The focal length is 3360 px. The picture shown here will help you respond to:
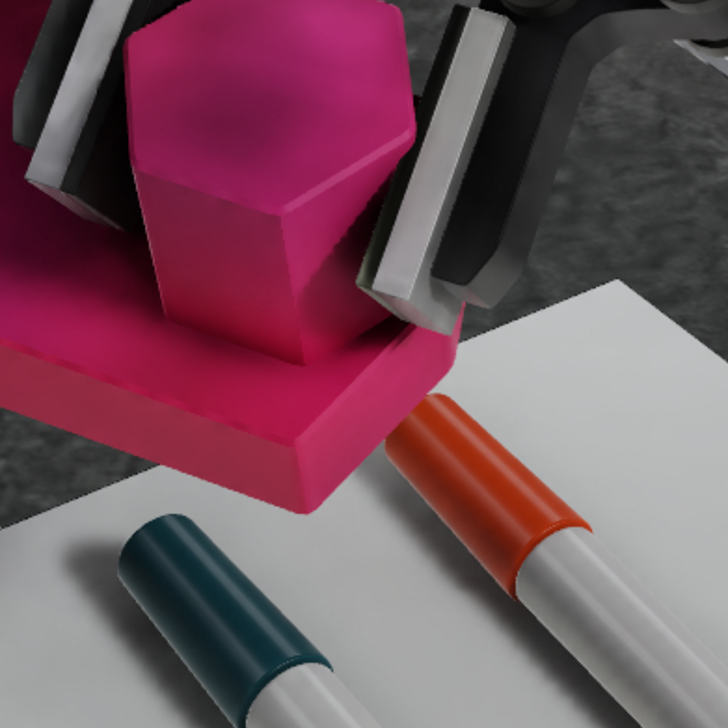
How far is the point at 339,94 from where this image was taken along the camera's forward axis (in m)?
0.406

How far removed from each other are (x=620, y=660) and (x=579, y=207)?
146.4 centimetres

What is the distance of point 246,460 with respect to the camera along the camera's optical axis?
0.427 meters

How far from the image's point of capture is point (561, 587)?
0.504 metres

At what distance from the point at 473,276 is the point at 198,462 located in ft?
0.168

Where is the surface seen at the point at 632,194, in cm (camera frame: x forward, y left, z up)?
(196.9, -15.7, 9.9)

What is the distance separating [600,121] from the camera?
6.653 ft

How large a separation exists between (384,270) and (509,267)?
0.018 meters

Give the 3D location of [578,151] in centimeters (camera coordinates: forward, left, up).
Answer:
(199.7, -12.7, 12.6)

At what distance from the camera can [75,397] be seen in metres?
0.433

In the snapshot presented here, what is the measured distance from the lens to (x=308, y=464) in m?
0.423

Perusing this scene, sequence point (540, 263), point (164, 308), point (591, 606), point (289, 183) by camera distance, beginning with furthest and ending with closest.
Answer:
point (540, 263) > point (591, 606) > point (164, 308) > point (289, 183)

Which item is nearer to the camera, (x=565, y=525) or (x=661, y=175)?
(x=565, y=525)

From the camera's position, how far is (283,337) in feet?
1.378

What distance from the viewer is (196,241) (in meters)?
0.410

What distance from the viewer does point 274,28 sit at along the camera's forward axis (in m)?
0.412

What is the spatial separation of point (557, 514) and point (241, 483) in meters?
0.092

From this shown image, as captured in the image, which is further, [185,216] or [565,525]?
[565,525]

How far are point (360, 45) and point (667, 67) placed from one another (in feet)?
5.569

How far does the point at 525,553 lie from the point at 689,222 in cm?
145.9

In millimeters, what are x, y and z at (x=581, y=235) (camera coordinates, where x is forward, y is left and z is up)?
(1927, -125, 74)

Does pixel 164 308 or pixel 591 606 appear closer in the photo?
pixel 164 308

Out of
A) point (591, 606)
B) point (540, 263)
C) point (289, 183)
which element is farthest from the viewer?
point (540, 263)
